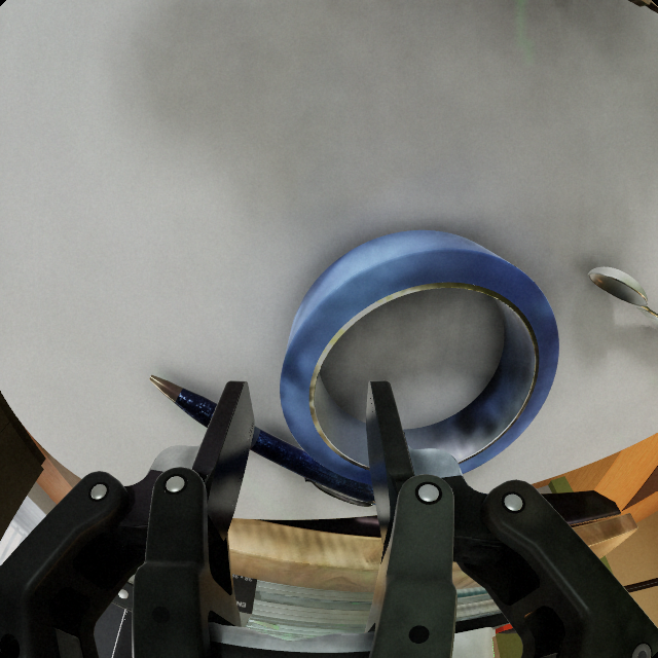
hand-cam up/down offset from the gripper's centerline to the point at (171, 323) (metres; use signs: + is up): 0.02
the spoons horizontal side vs hand: right
delta to the point at (556, 240) (gripper frame) (metres; count left and up and forward as positive): -0.09, 0.06, 0.02
